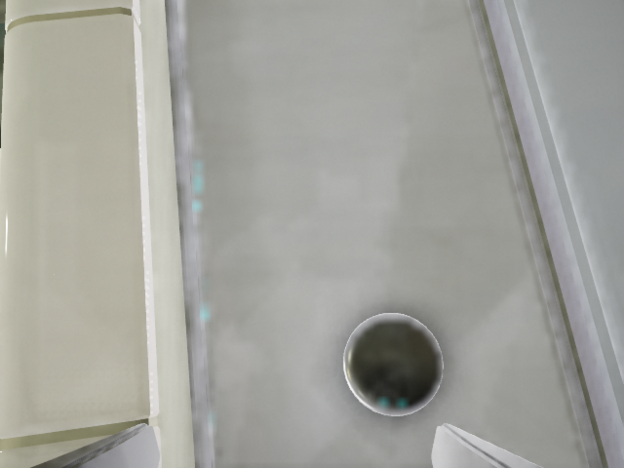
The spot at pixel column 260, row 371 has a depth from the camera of 17.4 centimetres.
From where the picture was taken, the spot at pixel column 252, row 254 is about 18.6 centimetres away.
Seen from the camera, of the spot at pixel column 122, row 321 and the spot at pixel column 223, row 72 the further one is the spot at pixel column 223, row 72.
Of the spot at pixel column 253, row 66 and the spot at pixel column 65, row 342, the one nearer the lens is the spot at pixel column 65, row 342.
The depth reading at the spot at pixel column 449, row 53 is 21.1 centimetres.
